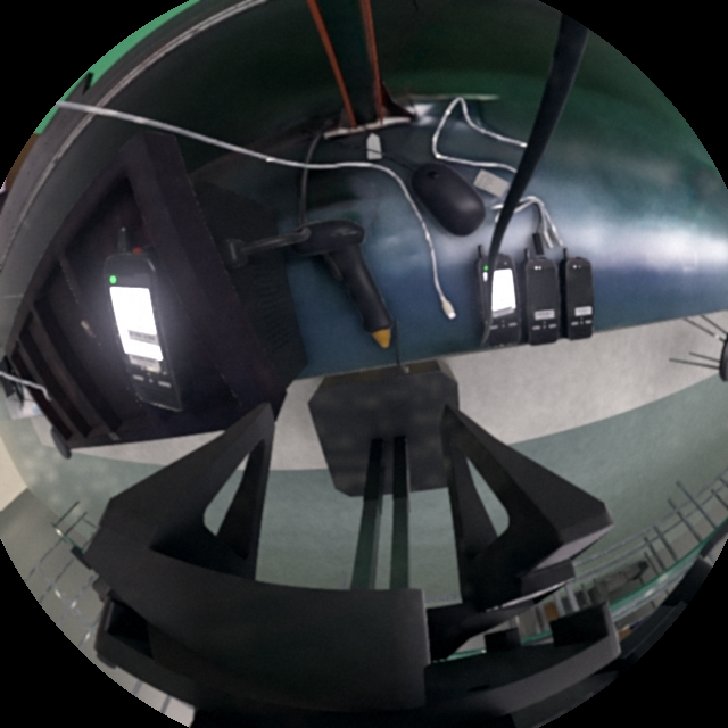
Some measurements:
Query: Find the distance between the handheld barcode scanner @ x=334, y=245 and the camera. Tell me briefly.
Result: Roughly 12.0 in from the viewpoint.
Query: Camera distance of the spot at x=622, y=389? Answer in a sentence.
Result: The spot at x=622, y=389 sits about 46.5 in away.
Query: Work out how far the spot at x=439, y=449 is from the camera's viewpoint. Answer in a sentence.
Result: The camera is 44.2 in from the spot at x=439, y=449.
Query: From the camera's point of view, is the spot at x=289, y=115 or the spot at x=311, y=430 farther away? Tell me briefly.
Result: Probably the spot at x=311, y=430.
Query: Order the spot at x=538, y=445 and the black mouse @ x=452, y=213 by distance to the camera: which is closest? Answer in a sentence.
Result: The black mouse @ x=452, y=213 is nearer the lens.
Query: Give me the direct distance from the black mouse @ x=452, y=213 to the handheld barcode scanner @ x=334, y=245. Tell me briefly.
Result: About 6.0 in, straight-line.
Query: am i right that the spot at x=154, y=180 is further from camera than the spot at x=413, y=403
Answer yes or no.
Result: no
